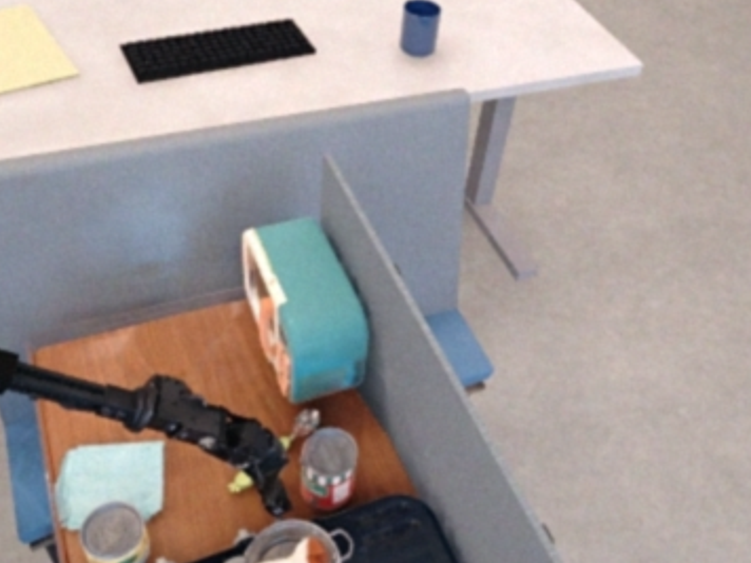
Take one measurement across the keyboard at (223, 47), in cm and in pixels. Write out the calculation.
Actual size ≈ 35.8 cm
Edge pixels: (126, 64), (305, 34)
Size in pixels = √((305 − 126)² + (64 − 34)²) = 181 px
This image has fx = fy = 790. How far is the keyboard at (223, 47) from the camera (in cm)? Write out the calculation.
Depth = focal length × actual size ÷ size in pixels = 790 × 35.8 ÷ 181 = 156.3 cm
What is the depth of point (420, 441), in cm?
96.2
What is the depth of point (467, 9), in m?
1.844
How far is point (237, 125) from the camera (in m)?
1.135
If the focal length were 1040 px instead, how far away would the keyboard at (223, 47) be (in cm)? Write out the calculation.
Depth = focal length × actual size ÷ size in pixels = 1040 × 35.8 ÷ 181 = 205.7 cm
